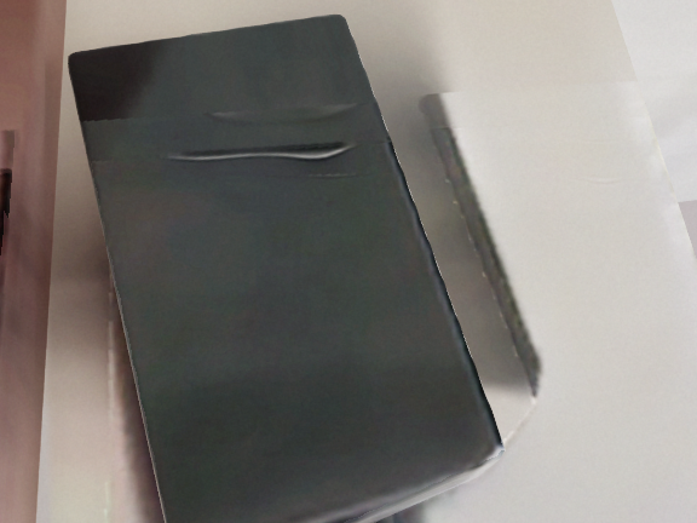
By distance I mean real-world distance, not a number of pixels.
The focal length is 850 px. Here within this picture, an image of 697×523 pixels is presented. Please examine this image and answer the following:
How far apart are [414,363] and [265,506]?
0.041 m

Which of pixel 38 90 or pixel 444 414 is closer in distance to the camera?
pixel 444 414

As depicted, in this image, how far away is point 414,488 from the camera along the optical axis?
0.162 m

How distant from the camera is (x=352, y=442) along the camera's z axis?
164mm

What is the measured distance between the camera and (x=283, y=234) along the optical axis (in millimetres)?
182

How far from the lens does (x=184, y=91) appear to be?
196 mm

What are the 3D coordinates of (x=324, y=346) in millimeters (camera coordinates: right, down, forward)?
(-5, 17, 172)

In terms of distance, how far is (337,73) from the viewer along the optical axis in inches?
7.99

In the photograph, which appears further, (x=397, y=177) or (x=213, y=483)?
(x=397, y=177)

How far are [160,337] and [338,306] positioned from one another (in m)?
0.036

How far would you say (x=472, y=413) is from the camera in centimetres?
16.9

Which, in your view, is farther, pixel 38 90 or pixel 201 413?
pixel 38 90

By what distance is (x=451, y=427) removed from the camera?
0.550 ft

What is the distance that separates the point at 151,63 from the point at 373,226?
0.214 ft

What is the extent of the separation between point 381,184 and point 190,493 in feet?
0.256

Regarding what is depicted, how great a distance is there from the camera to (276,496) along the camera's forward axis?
0.158 metres

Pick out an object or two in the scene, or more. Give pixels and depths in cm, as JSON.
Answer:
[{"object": "black power bank", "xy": [234, 156], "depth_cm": 18.9}]

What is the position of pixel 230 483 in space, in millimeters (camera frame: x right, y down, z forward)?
(-22, 41, 158)
